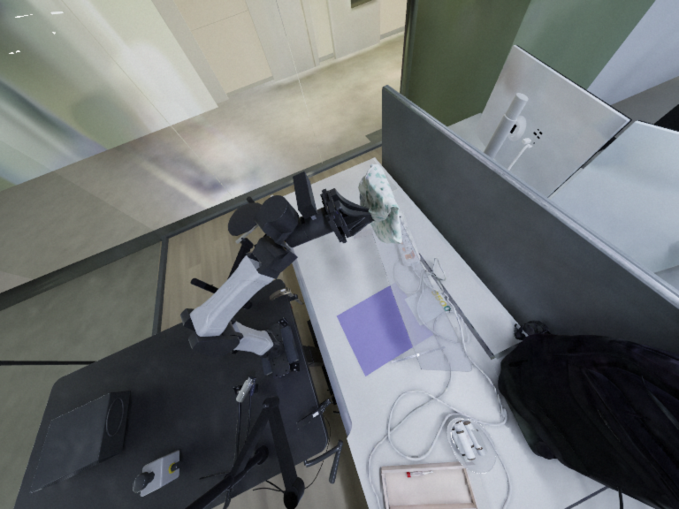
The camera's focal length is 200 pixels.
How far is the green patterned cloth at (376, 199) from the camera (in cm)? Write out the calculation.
Real size ~ 17.0 cm
Edge pixels: (366, 174), (395, 243)
Apparent size = sqrt((395 - 366)**2 + (243 - 174)**2) = 75 px
Depth = focal length * real size / apparent size = 200 * 17.0 / 75 = 45.3 cm
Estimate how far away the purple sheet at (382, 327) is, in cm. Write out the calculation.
Real size ~ 24.5 cm
Edge pixels: (350, 344), (402, 318)
Apparent size = sqrt((402 - 350)**2 + (344 - 318)**2) = 58 px
Depth = focal length * real size / apparent size = 200 * 24.5 / 58 = 84.5 cm
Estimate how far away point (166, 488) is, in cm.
68.7
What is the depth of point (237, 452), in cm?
66.6
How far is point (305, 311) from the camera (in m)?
1.66
